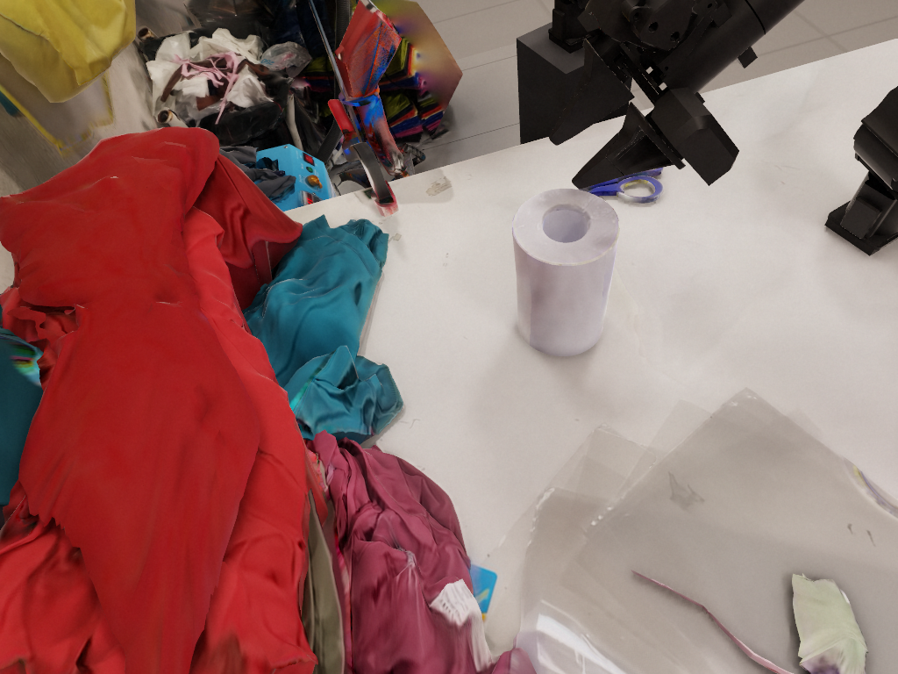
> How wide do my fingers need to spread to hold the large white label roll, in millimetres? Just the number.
88
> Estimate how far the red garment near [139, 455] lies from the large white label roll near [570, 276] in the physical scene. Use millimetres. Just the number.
351
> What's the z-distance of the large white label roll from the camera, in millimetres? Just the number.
475
